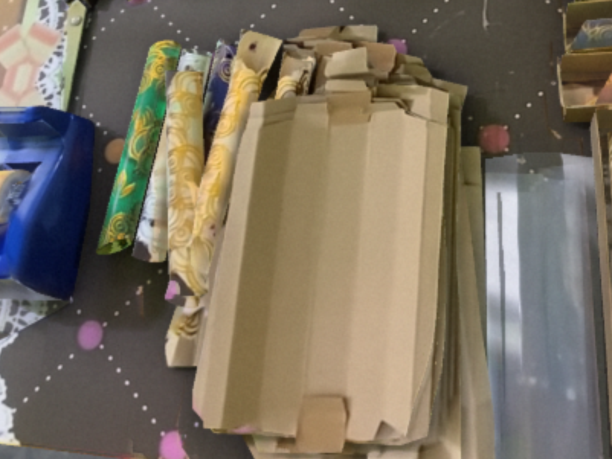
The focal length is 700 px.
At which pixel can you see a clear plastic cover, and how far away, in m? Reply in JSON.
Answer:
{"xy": [553, 191], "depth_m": 0.298}

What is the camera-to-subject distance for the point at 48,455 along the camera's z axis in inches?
23.48

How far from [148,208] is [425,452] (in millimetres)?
165

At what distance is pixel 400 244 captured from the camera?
0.299 meters

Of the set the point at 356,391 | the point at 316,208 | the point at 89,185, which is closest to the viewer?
the point at 356,391

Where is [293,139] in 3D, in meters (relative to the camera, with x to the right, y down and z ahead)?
(-0.006, -0.042, 0.322)

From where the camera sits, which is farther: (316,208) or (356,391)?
(316,208)

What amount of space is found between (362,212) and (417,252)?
0.029 metres

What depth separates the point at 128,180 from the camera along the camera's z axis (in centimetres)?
34.6

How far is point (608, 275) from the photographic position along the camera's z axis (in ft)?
0.927

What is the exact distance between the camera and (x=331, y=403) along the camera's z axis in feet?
0.955

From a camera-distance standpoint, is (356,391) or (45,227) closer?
(356,391)

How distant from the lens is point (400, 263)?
0.976 feet

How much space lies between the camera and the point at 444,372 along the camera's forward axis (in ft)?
0.958

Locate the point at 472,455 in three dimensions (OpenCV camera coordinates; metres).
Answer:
(0.065, 0.088, 0.288)

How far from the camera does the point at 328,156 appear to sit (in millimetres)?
316

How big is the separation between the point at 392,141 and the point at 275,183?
56 mm

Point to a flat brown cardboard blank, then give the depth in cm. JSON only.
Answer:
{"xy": [370, 295], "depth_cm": 29.7}

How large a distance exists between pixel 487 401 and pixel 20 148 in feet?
0.823
